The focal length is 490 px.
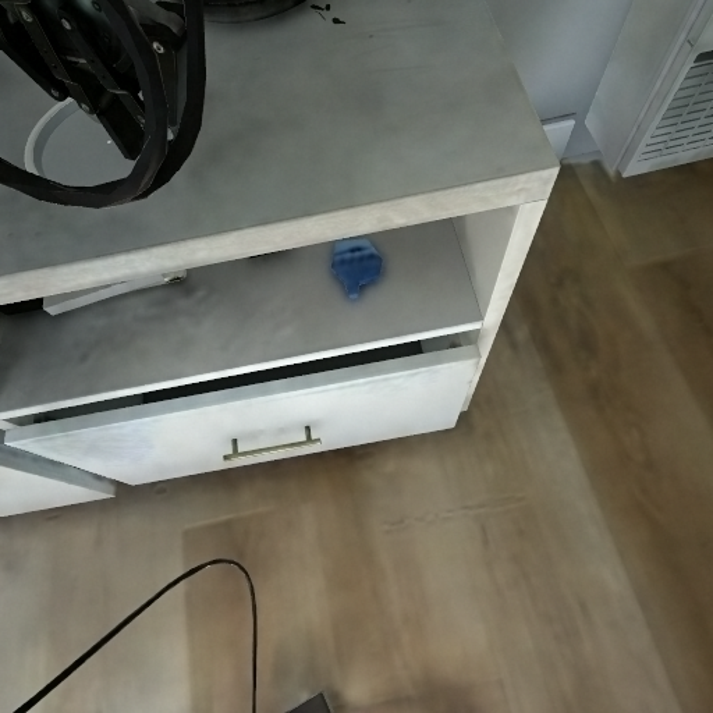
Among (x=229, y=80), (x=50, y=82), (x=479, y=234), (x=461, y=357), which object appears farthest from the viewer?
(x=461, y=357)

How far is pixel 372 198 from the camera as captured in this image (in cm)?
31.4

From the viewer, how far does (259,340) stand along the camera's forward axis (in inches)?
20.15

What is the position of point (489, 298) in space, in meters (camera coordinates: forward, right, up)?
(0.461, 0.126, 0.055)

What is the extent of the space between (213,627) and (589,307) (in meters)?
0.87

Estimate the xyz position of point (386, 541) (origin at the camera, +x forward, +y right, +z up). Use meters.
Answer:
(0.802, 0.049, -0.304)

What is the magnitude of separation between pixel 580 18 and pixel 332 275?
66.5cm

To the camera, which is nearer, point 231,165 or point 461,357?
point 231,165

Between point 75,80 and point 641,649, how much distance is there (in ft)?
3.05

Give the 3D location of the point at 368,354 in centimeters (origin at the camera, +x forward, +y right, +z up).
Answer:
(80.5, 2.0, 0.3)

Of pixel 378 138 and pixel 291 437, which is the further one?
pixel 291 437

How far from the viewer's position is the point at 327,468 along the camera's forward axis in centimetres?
85.9

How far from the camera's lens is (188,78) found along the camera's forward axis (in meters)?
0.18

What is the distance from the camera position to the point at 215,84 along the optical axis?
372 mm

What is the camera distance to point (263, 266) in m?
0.55

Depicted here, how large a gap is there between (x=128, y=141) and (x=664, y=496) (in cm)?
88.4

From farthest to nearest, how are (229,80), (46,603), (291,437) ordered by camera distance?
(46,603)
(291,437)
(229,80)

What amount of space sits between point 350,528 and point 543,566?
0.31m

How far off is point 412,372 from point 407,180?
0.799 feet

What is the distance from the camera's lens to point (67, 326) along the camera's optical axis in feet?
1.77

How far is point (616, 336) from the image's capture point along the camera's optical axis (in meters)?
0.91

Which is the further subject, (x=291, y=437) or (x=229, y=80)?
(x=291, y=437)

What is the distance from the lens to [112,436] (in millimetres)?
549
